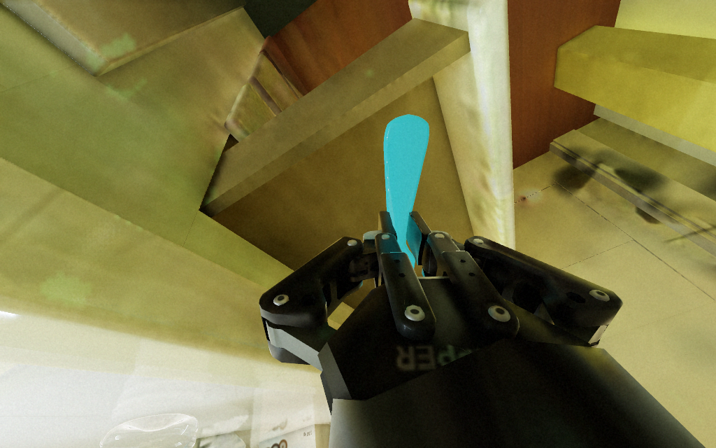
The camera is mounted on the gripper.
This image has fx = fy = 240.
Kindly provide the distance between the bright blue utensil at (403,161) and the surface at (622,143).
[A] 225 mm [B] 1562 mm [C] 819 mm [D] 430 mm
B
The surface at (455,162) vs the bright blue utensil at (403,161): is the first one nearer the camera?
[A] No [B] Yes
A
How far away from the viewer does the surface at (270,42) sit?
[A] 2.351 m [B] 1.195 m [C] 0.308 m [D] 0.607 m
D
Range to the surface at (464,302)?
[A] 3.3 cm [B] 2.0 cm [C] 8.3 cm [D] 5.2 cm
C
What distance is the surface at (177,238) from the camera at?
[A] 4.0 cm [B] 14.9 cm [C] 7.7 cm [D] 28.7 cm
B
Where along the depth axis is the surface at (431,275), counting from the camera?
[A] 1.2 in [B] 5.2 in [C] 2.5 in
B
